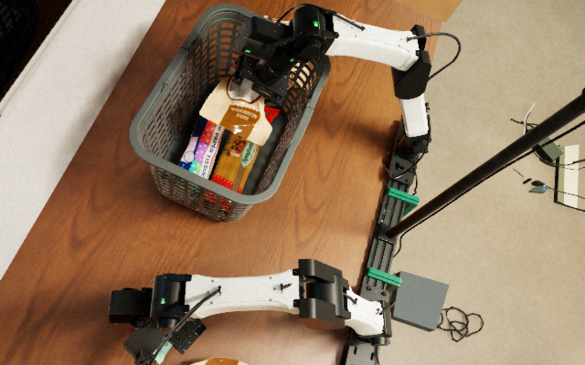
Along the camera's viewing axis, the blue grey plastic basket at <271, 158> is 129 centimetres out.
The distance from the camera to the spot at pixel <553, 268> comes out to 227 centimetres.
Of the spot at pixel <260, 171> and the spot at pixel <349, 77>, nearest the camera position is the spot at pixel <260, 171>.
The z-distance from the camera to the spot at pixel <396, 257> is 211 centimetres.
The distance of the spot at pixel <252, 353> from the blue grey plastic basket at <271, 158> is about 47 centimetres.
